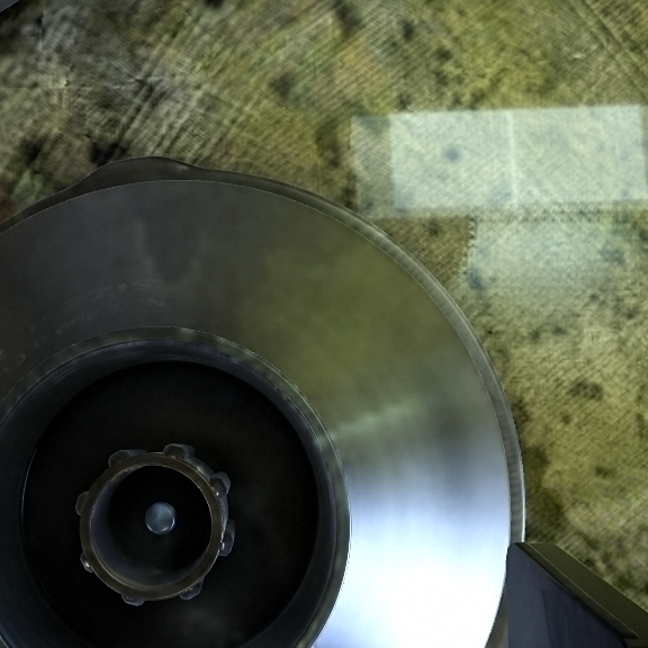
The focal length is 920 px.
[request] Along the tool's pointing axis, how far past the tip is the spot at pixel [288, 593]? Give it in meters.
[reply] Estimated 0.029 m.
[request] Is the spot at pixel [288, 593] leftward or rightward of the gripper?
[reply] Hmm, right.
